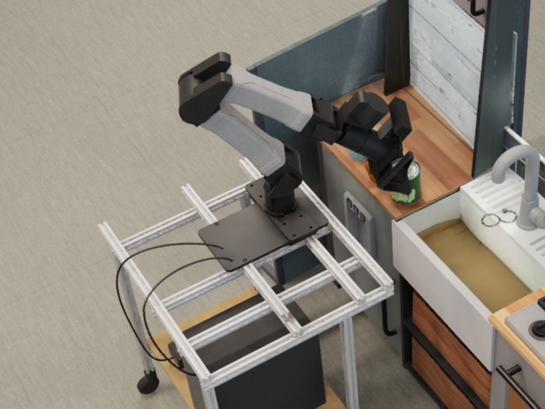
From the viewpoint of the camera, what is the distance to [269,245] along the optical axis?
8.096 ft

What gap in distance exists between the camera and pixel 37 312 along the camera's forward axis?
3.111 m

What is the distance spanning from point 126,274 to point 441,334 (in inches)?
27.29

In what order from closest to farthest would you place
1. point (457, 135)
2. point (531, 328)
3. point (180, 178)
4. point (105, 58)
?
point (531, 328), point (457, 135), point (180, 178), point (105, 58)

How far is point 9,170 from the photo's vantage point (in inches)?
138.12

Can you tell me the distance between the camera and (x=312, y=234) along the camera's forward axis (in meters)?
2.485

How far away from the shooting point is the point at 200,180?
340.1cm

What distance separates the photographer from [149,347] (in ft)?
9.139

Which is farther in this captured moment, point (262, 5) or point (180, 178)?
point (262, 5)

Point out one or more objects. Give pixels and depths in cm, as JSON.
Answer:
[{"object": "can", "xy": [400, 197], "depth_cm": 248.6}, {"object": "tap spout", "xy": [533, 160], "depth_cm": 230.4}]

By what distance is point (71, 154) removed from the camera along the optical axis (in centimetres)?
353.4

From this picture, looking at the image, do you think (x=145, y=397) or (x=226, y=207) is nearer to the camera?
(x=145, y=397)

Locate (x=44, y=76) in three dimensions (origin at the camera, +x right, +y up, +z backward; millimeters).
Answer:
(-720, 404, -3810)

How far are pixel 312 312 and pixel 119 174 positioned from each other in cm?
77.9

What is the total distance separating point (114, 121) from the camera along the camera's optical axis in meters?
3.622

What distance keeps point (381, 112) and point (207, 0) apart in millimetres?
1814

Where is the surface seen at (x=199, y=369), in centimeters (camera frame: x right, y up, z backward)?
(-13.8, -31.0, -226.9)

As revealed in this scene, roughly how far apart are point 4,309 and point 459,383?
1224 millimetres
